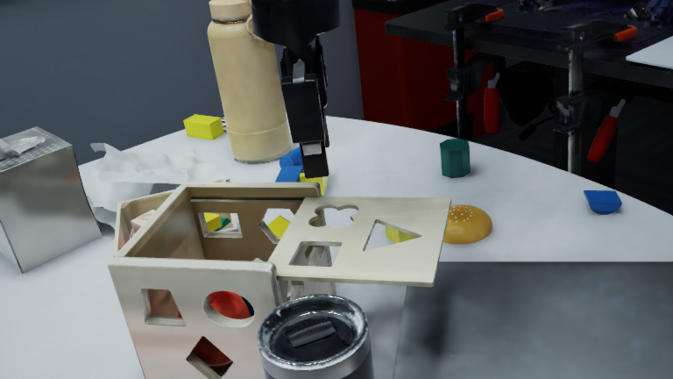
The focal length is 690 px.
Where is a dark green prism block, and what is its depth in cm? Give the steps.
Location: (454, 147)
Edges: (454, 138), (456, 177)
Span in the image = sqrt((456 - 454)^2 + (177 - 138)^2) = 39 px
Physical span ≈ 5.3 cm
Distance = focal length * physical span / span in the image = 690 * 5.3 / 39 = 93.8 cm
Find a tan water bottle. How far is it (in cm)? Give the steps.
Location: (244, 94)
Edges: (236, 20), (264, 161)
Span in the image = sqrt((264 - 236)^2 + (161 - 20)^2) = 144 px
Physical span ≈ 20.7 cm
Distance = focal length * physical span / span in the image = 690 * 20.7 / 144 = 99.2 cm
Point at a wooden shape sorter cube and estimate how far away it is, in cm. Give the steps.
Location: (145, 269)
Edges: (112, 280), (434, 280)
Span in the image = 434 - 112 = 322 px
Physical span ≈ 25.6 cm
Distance = focal length * physical span / span in the image = 690 * 25.6 / 322 = 54.9 cm
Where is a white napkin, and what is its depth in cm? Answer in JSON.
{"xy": [129, 175], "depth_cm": 87.0}
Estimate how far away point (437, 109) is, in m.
2.503
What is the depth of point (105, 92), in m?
2.050
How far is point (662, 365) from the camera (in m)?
0.536
